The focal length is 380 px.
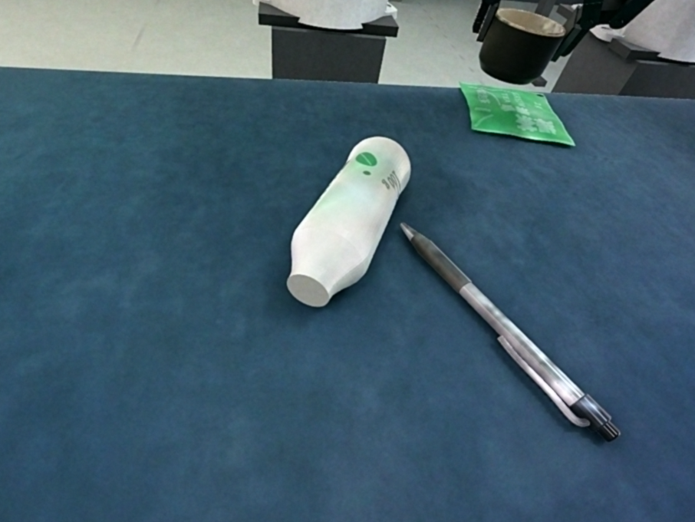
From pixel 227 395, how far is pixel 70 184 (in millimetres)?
170

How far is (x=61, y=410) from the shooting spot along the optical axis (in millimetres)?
141

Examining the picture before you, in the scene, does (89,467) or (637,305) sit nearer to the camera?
(89,467)

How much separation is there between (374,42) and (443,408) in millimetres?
452

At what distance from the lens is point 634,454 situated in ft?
0.530

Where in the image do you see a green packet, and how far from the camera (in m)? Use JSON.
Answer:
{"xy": [538, 116], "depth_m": 0.357}

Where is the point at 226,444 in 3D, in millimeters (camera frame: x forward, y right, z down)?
(142, -46, 69)

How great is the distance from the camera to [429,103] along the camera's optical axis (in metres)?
0.360

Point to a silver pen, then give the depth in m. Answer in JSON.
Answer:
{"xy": [581, 409], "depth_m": 0.164}

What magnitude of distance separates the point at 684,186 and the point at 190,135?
0.394 m

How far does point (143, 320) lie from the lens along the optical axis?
6.72 inches

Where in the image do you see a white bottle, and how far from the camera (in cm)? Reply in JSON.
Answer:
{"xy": [380, 180], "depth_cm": 20.3}

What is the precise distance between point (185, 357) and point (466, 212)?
0.632 ft

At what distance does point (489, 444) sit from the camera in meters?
0.156

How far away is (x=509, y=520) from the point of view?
0.139 m

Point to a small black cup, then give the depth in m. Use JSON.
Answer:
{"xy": [515, 31], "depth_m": 0.297}

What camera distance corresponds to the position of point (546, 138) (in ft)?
1.092

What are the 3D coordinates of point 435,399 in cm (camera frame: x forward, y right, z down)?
(16.5, 3.8, 6.0)

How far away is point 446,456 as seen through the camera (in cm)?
15.0

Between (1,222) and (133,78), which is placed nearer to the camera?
(1,222)

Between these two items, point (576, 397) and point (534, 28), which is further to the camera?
point (534, 28)
